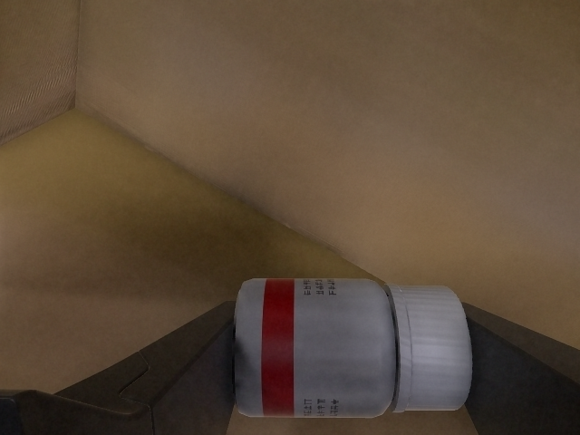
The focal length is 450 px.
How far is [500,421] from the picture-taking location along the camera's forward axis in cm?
8.0

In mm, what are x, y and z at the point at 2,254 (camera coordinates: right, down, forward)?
(-83, 11, 129)

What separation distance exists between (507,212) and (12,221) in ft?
0.499

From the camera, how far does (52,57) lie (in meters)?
0.156

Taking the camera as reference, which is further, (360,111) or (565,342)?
(565,342)

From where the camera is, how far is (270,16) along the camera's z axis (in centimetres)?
13.4

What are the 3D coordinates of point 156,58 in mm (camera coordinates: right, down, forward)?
(-46, -55, 156)

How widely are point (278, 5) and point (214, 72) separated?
3.2 centimetres

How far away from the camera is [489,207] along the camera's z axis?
0.465 ft

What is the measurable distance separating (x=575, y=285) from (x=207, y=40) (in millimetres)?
143

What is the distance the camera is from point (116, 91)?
0.170 meters

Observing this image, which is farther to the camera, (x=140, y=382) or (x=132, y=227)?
(x=132, y=227)

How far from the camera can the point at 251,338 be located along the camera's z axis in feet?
0.291

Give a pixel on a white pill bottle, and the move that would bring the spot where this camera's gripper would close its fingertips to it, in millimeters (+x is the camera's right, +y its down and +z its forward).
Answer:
(309, 338), offset (-7, -2, -20)

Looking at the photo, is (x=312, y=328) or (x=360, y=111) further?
(x=360, y=111)

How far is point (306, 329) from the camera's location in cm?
8.9

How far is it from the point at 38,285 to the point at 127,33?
8.8 cm

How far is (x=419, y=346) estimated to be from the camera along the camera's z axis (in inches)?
3.50
